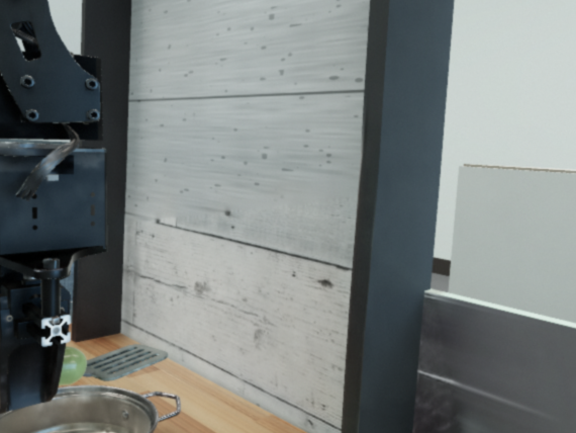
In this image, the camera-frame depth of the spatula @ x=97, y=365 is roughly 0.282 m.
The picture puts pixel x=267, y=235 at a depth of 0.410 m.
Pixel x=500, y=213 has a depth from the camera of 0.852 m.
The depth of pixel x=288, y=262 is 0.396 m.
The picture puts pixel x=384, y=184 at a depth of 0.288 m.
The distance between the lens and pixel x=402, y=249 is 0.307 m.
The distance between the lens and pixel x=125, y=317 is 0.562 m.
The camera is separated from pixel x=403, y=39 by 0.285 m.
